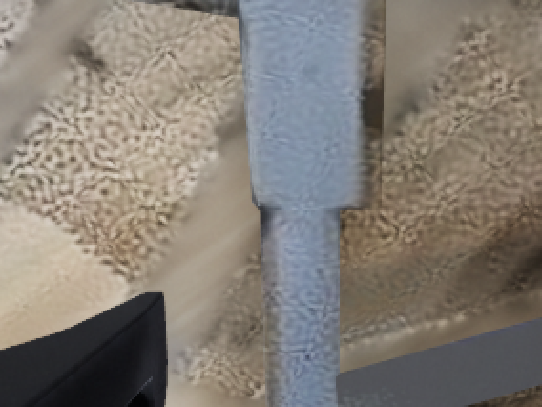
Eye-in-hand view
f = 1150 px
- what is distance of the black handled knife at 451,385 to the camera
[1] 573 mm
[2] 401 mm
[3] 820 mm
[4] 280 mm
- 4
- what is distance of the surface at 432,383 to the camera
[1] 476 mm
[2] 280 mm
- 2
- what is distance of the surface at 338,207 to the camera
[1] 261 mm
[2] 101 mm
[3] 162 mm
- 1
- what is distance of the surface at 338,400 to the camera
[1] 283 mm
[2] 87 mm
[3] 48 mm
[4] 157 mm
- 1
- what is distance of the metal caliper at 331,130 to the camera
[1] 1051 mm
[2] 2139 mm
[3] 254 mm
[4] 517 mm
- 3
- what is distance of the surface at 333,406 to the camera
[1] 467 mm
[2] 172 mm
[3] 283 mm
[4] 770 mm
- 3
